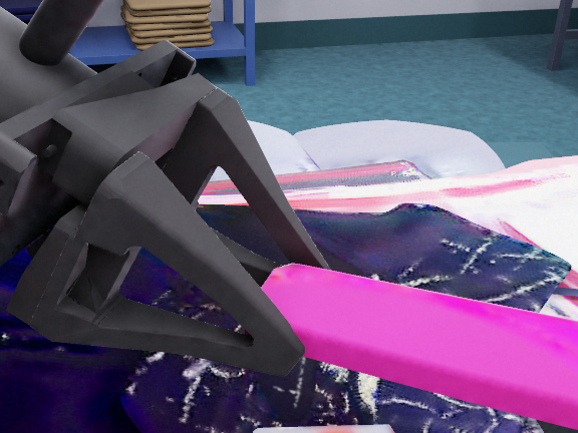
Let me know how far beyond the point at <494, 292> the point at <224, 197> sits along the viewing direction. 122 mm
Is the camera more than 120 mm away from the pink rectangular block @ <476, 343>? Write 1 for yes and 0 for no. 1
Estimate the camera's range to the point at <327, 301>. 223 mm
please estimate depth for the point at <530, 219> 512 mm
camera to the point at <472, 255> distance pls 441 mm
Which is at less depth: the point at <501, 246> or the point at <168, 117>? The point at <168, 117>
